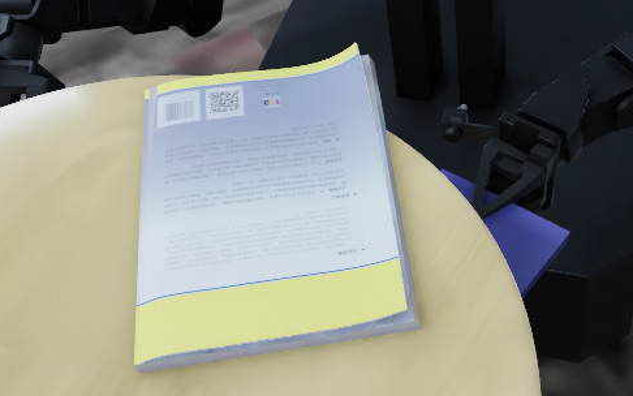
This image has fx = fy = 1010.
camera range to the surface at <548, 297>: 1290 millimetres
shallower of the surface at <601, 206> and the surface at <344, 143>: The surface at <344, 143>
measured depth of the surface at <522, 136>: 996 millimetres
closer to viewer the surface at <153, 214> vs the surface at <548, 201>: The surface at <153, 214>
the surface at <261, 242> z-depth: 712 millimetres
